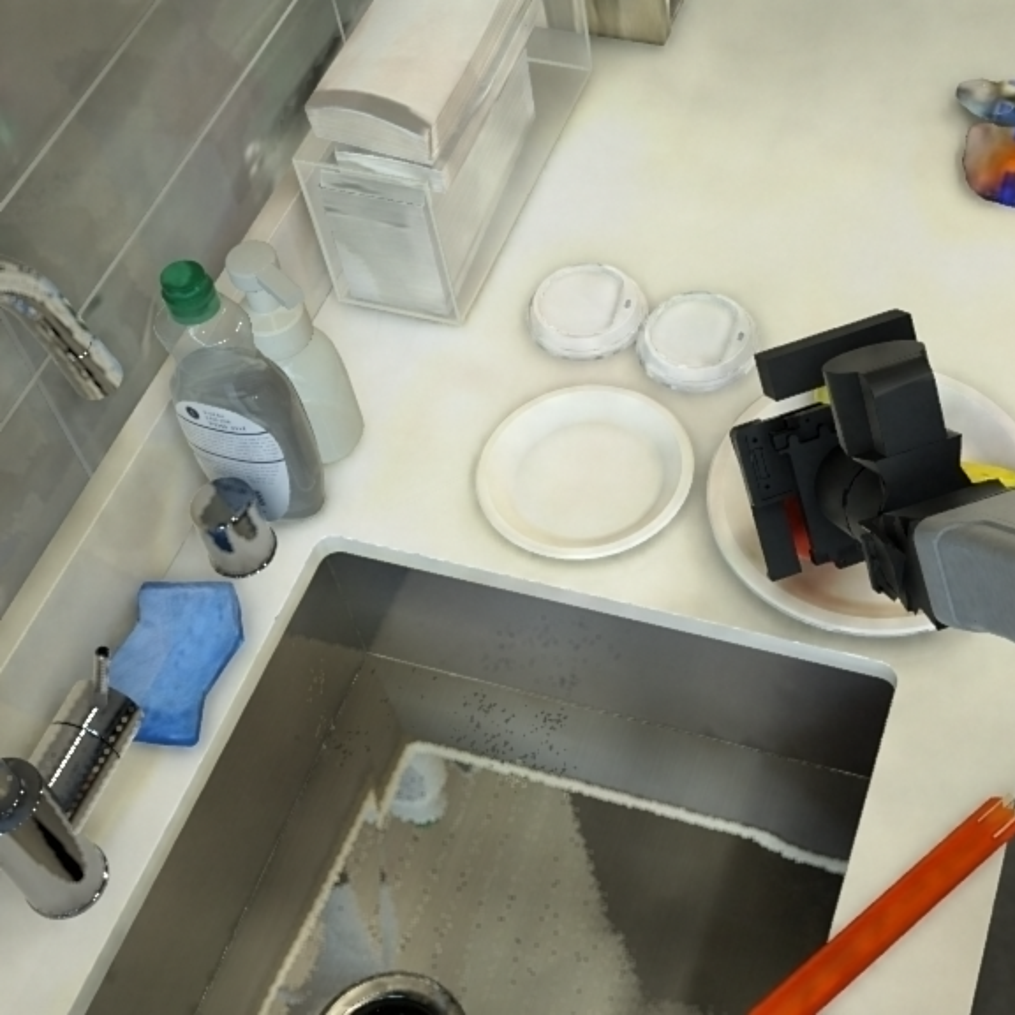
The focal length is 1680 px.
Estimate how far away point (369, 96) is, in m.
1.122
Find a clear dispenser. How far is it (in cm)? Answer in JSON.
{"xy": [469, 224], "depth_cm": 124.8}
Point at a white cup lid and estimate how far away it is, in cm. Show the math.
Pixel: (573, 314)
Edges: (527, 311), (648, 311)
Size in the image = 648 - 527 = 121 px
Actual size ~ 9.1 cm
Distance from the camera = focal length * actual size / size in the image = 1680 * 9.1 / 121 = 126.3 cm
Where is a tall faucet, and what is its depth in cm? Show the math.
Pixel: (51, 807)
Edges: (35, 911), (86, 680)
Size in the image = sqrt((86 - 35)**2 + (911 - 680)**2) = 237 px
Actual size ~ 13.9 cm
Distance from the camera = focal length * actual size / size in the image = 1680 * 13.9 / 237 = 98.5 cm
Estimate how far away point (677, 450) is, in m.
1.176
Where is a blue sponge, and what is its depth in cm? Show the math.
Pixel: (173, 635)
Edges: (140, 741), (205, 581)
Size in the image = sqrt((205 - 140)**2 + (741 - 581)**2) = 173 px
Actual size ~ 11.3 cm
Distance from the camera = focal length * actual size / size in the image = 1680 * 11.3 / 173 = 109.7 cm
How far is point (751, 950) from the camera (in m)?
1.148
